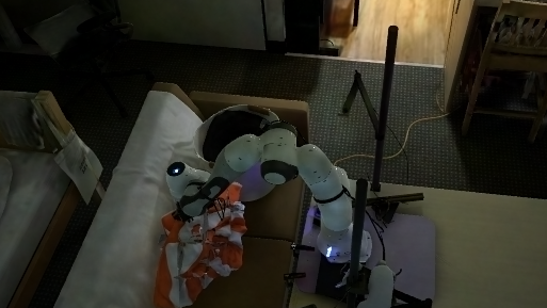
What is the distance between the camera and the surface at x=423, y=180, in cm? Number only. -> 334
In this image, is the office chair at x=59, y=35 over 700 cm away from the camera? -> No.
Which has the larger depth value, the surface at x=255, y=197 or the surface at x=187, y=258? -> surface at x=255, y=197
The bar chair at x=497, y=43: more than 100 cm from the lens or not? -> Yes.
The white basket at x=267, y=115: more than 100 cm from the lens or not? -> Yes.
